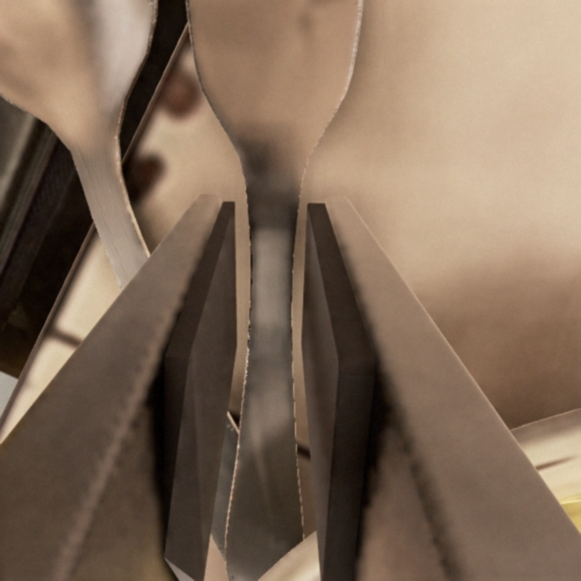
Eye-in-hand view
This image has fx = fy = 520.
### Camera distance of the silver fork at x=275, y=46, in cm? Round it. Say it as you would aloud.
Eight centimetres.

### checking depth order, the surface at x=159, y=105 or the surface at x=237, y=416 nearer the camera?
The surface at x=159, y=105.

### Compute the depth of the surface at x=19, y=371 in camera coordinates. I need it in cm. Round it. Say it as you would aloud.
Thirty-seven centimetres.

### I'm trying to tell which is farther from the camera, the surface at x=248, y=403 or the surface at x=149, y=61.
The surface at x=149, y=61.

